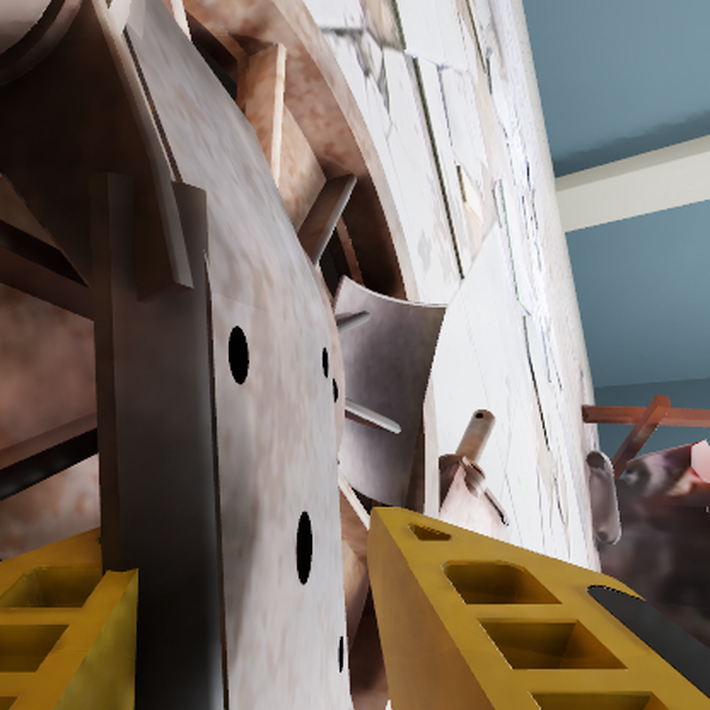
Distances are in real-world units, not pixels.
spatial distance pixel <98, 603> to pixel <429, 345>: 0.230 meters
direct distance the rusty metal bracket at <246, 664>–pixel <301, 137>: 0.217 meters
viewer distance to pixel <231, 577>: 0.077 meters
